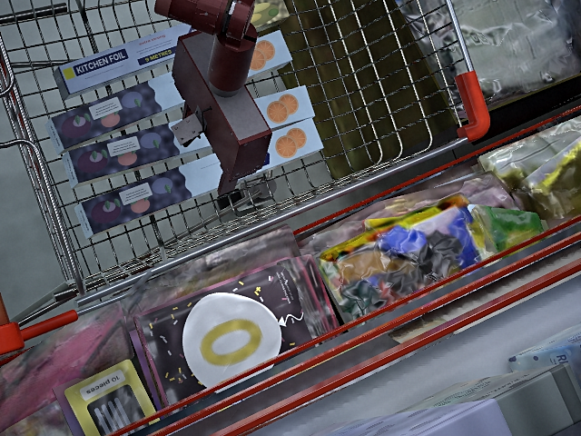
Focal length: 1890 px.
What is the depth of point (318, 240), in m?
2.13
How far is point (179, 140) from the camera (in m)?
2.26
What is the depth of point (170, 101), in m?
2.40
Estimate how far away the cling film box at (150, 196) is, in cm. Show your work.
Physical size ~ 4.5 cm
Edges: (144, 179), (157, 212)
Apparent size = sqrt((157 - 144)**2 + (212 - 179)**2) = 35 px
Depth = focal length * physical size / apparent size = 1890 * 4.5 / 35 = 243.0 cm
